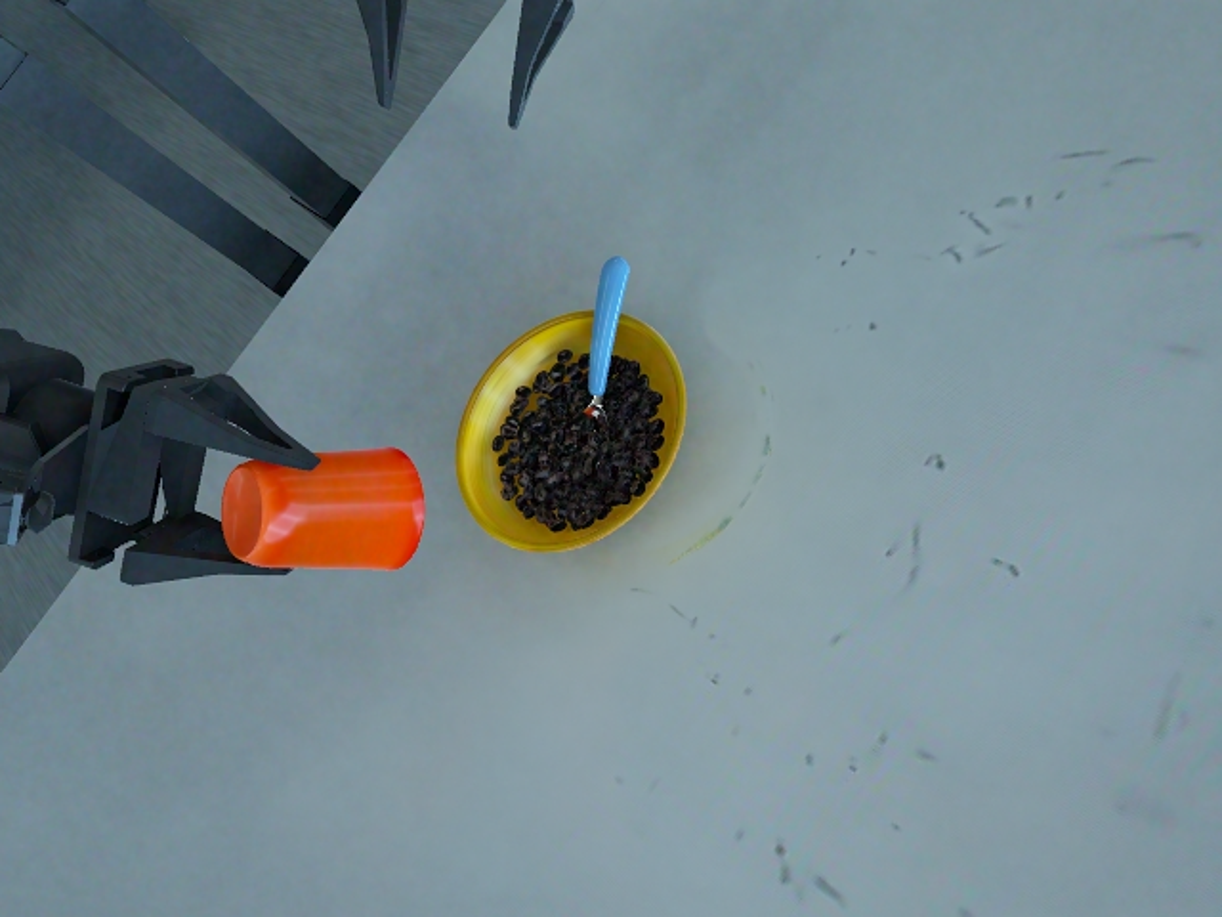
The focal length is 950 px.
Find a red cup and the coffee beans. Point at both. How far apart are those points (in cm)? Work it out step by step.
Red cup: at (289, 505), depth ~ 46.8 cm
Coffee beans: at (571, 467), depth ~ 56.8 cm
Gap in the image plane ~ 13.6 cm
Depth gap = 56.8 - 46.8 = 10.0 cm
Distance = sqrt(gap in the image plane**2 + depth gap**2) = sqrt(13.6**2 + 10.0**2) = 16.9 cm
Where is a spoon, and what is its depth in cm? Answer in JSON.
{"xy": [602, 325], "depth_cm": 55.9}
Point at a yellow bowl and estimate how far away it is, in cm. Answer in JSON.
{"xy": [484, 474], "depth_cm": 58.5}
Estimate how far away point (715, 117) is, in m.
0.656
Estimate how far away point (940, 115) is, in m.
0.574
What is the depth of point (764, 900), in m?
0.458
